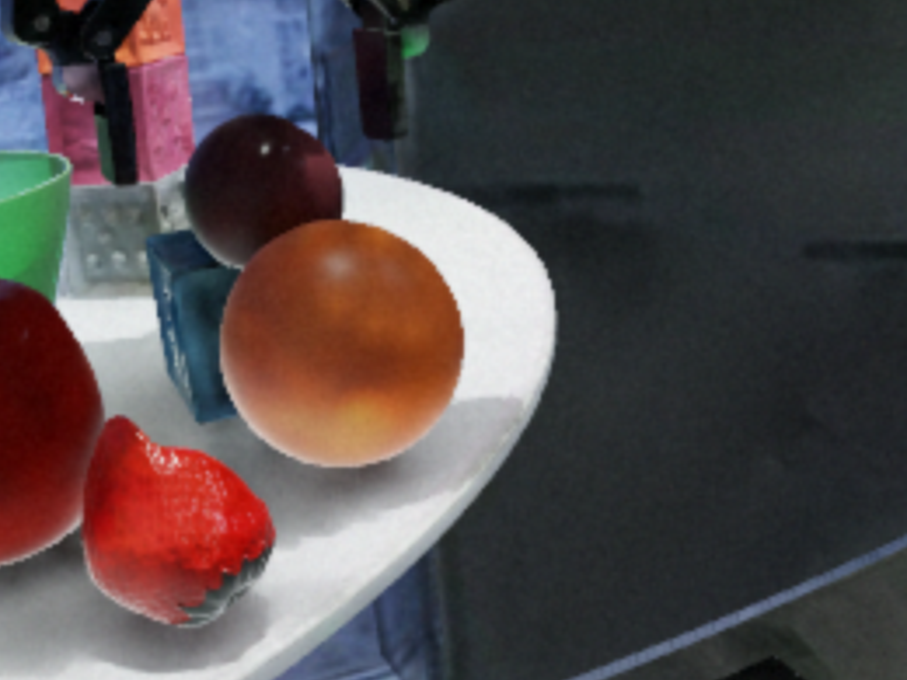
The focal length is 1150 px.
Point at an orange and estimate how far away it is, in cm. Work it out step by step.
Location: (364, 312)
Endpoints: (341, 219), (341, 467)
Size in pixels = 467 - 219 = 248 px
Real size ~ 7.0 cm
Distance = focal length * real size / size in pixels = 1150 * 7.0 / 248 = 32.5 cm
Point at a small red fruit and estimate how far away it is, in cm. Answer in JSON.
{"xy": [186, 535], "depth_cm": 23.3}
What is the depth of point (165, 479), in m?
0.238
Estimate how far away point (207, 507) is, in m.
0.239
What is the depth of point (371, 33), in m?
0.371
